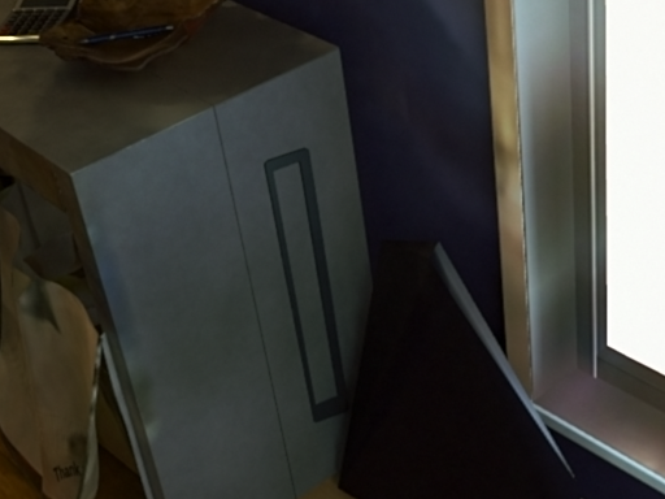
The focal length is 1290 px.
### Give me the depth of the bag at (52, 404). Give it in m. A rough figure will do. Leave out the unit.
2.1

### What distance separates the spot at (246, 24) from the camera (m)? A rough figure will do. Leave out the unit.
2.0

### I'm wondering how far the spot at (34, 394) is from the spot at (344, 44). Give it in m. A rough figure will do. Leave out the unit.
0.8

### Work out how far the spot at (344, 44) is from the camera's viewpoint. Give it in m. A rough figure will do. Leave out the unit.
1.9

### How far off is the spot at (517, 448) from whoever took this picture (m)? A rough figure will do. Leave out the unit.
1.8

